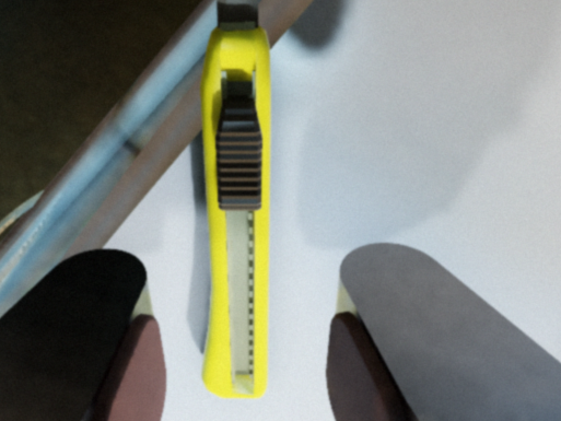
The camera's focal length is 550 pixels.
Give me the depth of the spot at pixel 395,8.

12.0 cm or so.

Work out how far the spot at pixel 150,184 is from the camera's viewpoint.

Looks like 14.5 cm.

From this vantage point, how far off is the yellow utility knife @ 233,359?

I'd estimate 16.7 cm.

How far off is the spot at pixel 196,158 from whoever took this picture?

13.7 cm from the camera.

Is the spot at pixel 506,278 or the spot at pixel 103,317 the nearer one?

The spot at pixel 103,317, it seems.

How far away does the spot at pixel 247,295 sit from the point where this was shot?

Maybe 15.4 cm.

